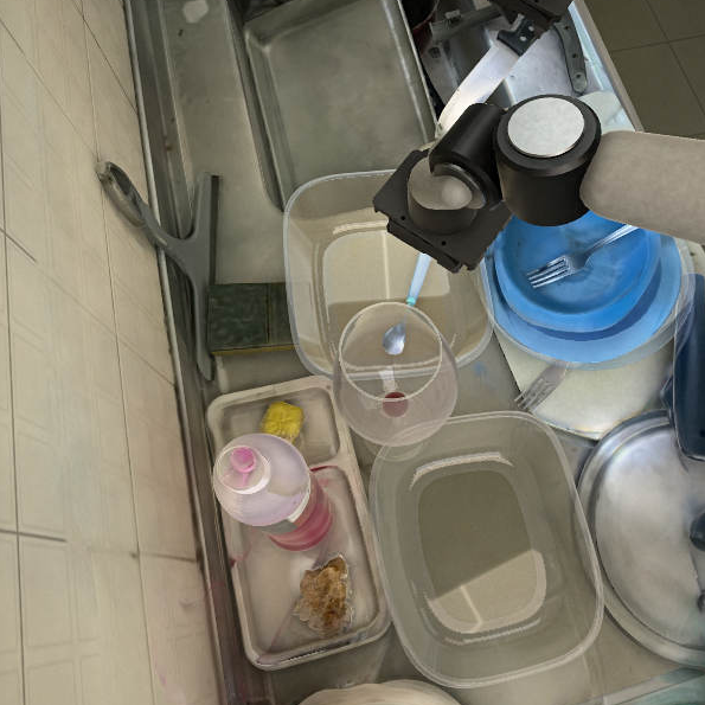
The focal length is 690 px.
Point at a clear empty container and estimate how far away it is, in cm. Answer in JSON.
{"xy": [460, 557], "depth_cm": 66.3}
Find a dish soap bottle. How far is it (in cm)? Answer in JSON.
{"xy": [303, 512], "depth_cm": 52.4}
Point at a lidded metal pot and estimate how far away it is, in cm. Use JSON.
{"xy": [684, 585], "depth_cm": 63.3}
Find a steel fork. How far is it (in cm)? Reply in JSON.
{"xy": [576, 258], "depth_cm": 73.6}
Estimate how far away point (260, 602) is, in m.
0.630
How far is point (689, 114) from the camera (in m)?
2.063
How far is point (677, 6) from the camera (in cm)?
223.4
